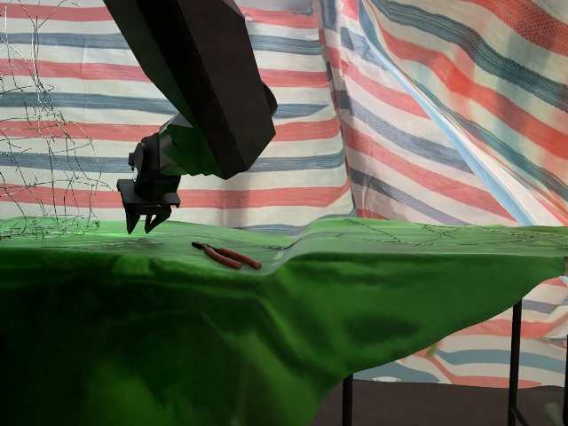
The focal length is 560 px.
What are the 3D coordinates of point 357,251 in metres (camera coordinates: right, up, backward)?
(0.120, -0.063, -0.914)

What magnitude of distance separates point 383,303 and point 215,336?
0.265 metres

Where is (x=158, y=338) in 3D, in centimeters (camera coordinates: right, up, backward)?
(-19.3, -19.3, -85.4)

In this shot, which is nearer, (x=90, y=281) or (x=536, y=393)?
(x=90, y=281)

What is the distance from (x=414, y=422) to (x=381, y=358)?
77.5cm

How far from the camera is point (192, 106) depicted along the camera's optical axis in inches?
21.42

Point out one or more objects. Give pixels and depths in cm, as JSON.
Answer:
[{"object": "red handled pliers", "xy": [215, 256], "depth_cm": 92.5}]

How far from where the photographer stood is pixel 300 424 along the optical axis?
84.8cm

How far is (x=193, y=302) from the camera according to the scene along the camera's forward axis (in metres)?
0.863

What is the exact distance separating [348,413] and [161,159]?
53.2cm

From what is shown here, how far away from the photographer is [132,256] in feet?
2.938

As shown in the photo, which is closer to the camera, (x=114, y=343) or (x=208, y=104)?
(x=208, y=104)

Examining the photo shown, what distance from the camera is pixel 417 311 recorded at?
854 millimetres

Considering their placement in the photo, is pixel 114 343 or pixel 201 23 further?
pixel 114 343

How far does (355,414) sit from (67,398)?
92.1 cm

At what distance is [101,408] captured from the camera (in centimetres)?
83.8

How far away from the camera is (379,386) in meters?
1.739

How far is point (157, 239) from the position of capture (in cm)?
106.3
